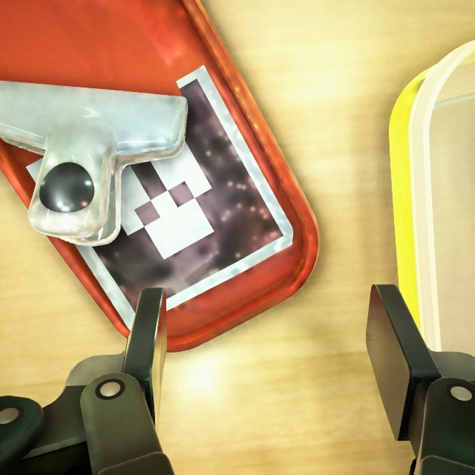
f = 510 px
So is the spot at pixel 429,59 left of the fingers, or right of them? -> right
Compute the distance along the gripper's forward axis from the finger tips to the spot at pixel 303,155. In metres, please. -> Around 0.116 metres to go.
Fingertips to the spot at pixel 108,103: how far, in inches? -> Close to 5.1 inches.
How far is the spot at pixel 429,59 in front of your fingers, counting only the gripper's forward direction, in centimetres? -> 12.6 centimetres along the approach axis.
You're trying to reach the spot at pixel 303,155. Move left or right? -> Right.
